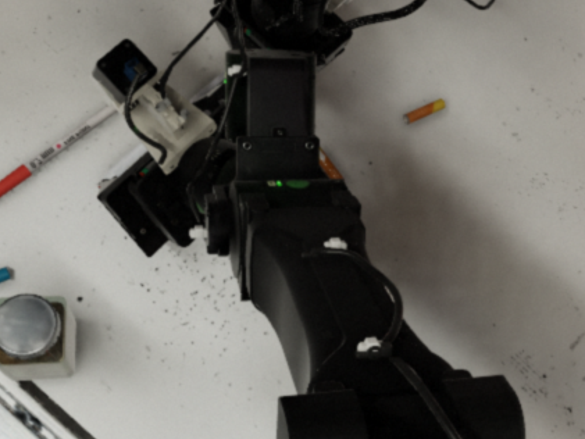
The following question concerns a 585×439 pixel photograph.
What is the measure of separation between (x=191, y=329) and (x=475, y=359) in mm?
249

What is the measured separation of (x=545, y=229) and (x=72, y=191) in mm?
427

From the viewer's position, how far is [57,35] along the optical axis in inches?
31.31

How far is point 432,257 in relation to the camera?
2.582ft

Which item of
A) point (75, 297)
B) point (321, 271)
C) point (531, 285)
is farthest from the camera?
point (531, 285)

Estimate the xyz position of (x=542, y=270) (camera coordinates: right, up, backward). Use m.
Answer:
(0.233, -0.048, -0.800)

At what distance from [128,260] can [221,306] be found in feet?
0.281

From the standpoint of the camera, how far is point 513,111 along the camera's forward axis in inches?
33.25

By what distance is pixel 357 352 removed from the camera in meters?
0.355

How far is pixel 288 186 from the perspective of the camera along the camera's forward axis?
52.2cm

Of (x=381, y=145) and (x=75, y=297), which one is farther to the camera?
(x=381, y=145)

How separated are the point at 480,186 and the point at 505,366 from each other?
169 millimetres

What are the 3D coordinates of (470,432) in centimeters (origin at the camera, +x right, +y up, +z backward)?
(6.6, -7.9, -32.0)

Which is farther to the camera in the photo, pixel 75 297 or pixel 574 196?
pixel 574 196

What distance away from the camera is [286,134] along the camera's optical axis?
554mm

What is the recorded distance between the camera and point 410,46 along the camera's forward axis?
33.39 inches

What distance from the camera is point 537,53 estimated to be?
2.850ft
